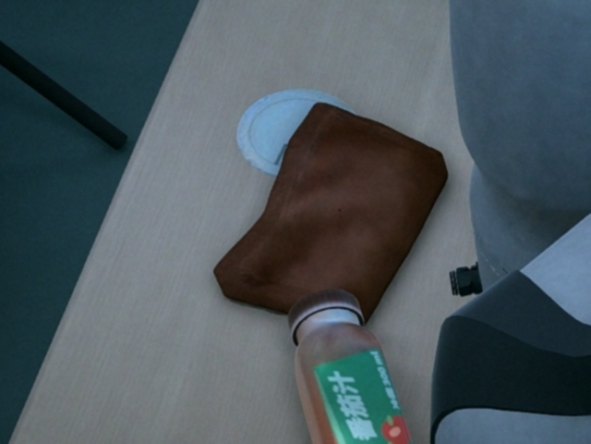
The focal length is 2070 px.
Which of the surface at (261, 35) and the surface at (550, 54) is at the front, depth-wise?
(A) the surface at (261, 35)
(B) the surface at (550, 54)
(B) the surface at (550, 54)
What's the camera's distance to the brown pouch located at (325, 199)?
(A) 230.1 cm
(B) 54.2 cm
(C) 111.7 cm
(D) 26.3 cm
(C) 111.7 cm
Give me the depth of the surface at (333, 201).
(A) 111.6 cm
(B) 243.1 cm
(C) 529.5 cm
(A) 111.6 cm
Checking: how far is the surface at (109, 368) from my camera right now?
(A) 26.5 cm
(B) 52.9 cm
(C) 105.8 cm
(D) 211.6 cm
(C) 105.8 cm
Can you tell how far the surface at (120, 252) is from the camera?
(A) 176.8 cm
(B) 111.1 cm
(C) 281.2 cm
(B) 111.1 cm
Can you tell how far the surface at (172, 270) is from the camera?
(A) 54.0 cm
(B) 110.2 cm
(B) 110.2 cm
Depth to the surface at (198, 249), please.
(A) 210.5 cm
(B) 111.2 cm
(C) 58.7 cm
(B) 111.2 cm
